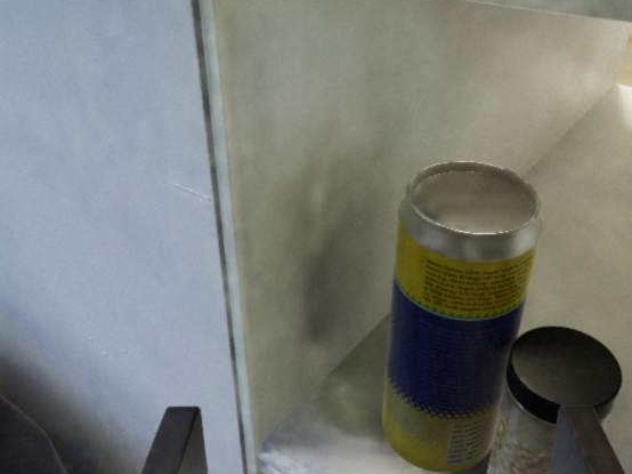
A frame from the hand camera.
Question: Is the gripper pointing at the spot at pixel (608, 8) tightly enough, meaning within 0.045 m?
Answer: No.

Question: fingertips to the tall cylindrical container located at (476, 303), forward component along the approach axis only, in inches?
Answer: 4.0 in.

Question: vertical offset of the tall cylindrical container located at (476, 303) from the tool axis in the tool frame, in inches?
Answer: Down 1.1 in.

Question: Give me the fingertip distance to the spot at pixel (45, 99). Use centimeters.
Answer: 22.3 cm.

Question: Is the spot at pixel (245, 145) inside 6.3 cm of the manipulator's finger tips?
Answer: No.

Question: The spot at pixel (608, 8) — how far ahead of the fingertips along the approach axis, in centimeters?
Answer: 4.3 cm.

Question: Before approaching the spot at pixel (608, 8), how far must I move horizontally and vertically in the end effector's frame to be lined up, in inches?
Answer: Right 2.2 in and up 3.4 in.

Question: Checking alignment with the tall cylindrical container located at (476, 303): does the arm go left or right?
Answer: Right.

